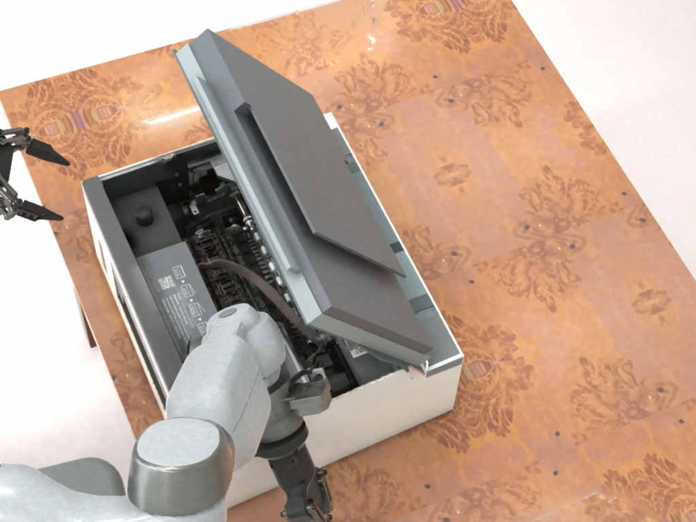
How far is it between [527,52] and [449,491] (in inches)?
31.21

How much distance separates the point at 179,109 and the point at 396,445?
666 millimetres

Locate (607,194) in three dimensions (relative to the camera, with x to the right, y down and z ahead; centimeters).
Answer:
(40.1, -10.3, 225.9)

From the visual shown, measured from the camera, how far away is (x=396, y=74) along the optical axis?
2.371 meters

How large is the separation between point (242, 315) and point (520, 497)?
1.782 feet

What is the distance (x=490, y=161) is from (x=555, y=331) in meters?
0.313

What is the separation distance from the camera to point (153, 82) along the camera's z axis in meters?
2.346

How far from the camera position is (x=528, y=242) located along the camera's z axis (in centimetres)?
220.6

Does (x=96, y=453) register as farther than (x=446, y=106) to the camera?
Yes

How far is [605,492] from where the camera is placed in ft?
6.543

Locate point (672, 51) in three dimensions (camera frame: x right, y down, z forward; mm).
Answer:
(750, -483, 3384)

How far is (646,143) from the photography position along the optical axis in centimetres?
324.1

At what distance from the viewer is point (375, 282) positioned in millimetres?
1821

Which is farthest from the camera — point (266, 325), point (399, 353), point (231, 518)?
point (231, 518)

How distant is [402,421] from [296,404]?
34.7cm

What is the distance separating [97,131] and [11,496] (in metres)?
1.063

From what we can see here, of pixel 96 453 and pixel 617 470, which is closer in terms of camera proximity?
pixel 617 470

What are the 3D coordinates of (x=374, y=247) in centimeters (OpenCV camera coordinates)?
(3.4, -1.8, 184.4)

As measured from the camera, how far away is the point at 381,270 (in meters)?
1.872

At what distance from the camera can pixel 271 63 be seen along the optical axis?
237.5cm

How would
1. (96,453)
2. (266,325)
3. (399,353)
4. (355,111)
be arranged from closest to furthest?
(266,325)
(399,353)
(355,111)
(96,453)

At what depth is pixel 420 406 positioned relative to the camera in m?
1.989

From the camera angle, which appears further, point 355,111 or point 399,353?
point 355,111
